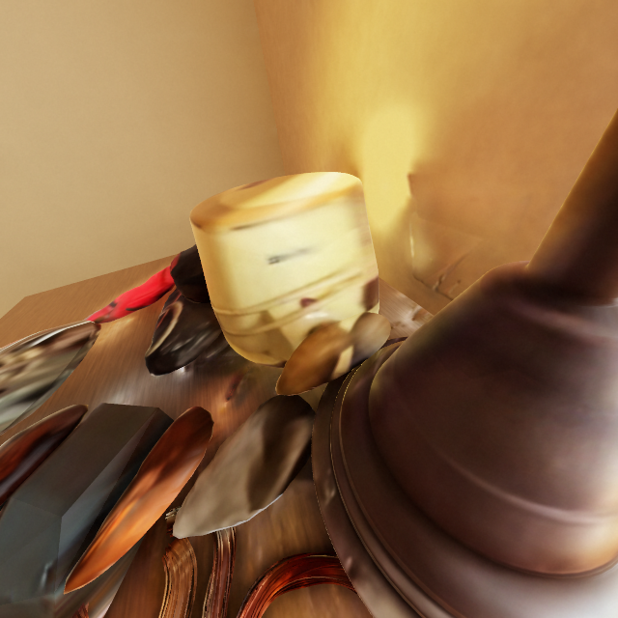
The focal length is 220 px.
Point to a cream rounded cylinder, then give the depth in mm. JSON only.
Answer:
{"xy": [303, 313], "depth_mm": 198}

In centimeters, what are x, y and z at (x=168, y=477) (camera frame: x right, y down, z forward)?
(-8.8, 10.6, 13.8)

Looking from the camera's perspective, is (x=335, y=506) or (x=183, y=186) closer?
(x=335, y=506)

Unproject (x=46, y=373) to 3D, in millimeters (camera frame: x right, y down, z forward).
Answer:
(-228, 56, 191)

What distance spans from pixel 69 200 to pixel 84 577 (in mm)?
1276

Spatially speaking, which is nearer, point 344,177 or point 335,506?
point 335,506

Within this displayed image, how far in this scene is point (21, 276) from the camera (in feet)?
3.114

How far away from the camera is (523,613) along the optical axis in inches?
3.27

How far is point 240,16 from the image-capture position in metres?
0.794

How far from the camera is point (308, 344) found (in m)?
0.194

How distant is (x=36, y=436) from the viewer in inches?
6.27

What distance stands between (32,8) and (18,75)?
18.4cm

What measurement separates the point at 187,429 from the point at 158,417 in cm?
3.3

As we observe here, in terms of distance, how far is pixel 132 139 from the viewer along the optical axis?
85.6 cm

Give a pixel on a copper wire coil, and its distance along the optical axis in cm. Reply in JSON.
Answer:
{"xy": [183, 576], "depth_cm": 13.6}

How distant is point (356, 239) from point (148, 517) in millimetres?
238

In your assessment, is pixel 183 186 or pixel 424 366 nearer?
pixel 424 366

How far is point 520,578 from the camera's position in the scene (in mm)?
86

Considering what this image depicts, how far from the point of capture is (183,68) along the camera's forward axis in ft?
2.650
